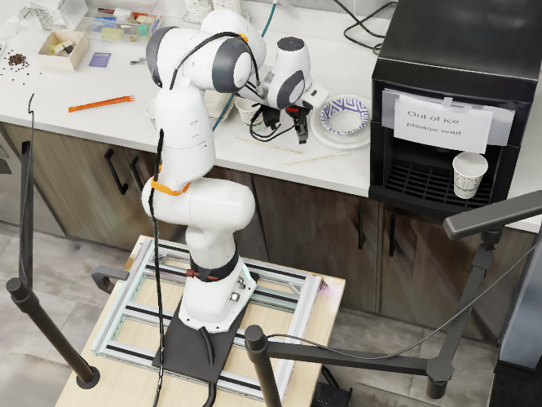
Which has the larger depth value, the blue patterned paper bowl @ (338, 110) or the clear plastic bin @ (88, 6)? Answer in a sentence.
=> In terms of distance to the camera, between the blue patterned paper bowl @ (338, 110) and the clear plastic bin @ (88, 6) the larger belongs to the clear plastic bin.
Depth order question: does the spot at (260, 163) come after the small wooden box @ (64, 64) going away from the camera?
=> no
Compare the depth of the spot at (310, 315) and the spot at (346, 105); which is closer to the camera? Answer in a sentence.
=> Between the spot at (310, 315) and the spot at (346, 105), the one more in the foreground is the spot at (310, 315).
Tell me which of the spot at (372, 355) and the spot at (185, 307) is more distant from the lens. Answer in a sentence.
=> Depth comparison of the spot at (372, 355) and the spot at (185, 307): the farther is the spot at (185, 307).
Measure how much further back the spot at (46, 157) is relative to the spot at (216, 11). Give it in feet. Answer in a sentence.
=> The depth gap between the spot at (216, 11) and the farther spot at (46, 157) is 3.6 ft.
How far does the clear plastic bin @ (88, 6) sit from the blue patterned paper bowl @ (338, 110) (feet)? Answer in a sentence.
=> The blue patterned paper bowl @ (338, 110) and the clear plastic bin @ (88, 6) are 3.5 ft apart.
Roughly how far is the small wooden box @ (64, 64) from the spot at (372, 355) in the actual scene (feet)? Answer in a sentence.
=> The distance separating the small wooden box @ (64, 64) and the spot at (372, 355) is roughly 5.6 ft.
